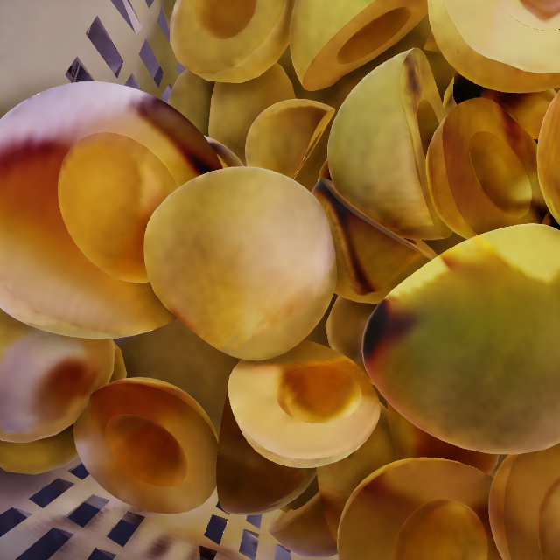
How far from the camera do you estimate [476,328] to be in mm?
122

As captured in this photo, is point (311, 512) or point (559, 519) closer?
point (559, 519)

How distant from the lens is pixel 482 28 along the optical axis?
0.14 metres

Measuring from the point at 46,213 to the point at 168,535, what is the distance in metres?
0.15

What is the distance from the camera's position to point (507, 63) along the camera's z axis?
13.9cm

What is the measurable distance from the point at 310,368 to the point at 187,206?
0.224 ft

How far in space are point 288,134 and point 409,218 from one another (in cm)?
5.9

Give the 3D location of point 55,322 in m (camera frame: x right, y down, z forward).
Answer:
(-0.066, 0.012, 0.139)

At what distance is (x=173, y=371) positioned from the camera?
227 mm

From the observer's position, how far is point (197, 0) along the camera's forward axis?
199mm

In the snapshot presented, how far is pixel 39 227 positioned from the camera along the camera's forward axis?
0.14 m

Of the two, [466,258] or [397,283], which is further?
[397,283]

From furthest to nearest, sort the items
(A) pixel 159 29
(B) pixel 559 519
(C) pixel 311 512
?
(A) pixel 159 29, (C) pixel 311 512, (B) pixel 559 519

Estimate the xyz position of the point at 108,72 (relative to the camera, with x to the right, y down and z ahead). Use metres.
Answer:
(-0.071, -0.086, 0.196)

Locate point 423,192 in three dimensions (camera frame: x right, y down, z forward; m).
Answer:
(0.043, -0.026, 0.141)

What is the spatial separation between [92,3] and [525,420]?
194 mm

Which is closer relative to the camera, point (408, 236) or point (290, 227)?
point (290, 227)

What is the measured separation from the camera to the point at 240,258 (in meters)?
0.14

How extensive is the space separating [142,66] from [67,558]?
0.664 ft

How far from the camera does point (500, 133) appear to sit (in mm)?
149

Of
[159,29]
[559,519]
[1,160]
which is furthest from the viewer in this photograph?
[159,29]

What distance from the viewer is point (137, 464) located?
0.19 metres

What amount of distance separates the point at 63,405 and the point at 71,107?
0.328ft
